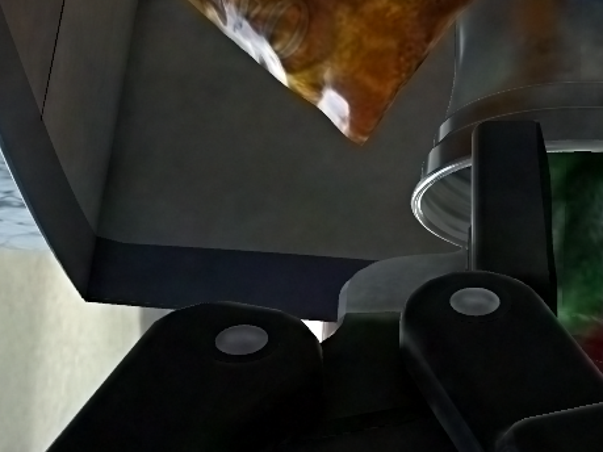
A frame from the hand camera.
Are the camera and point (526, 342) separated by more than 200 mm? No.
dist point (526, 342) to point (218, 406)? 24 mm.
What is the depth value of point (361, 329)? 129 mm.
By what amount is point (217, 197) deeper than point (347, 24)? 183 mm.
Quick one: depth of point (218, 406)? 111 mm.
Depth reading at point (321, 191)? 552 mm.
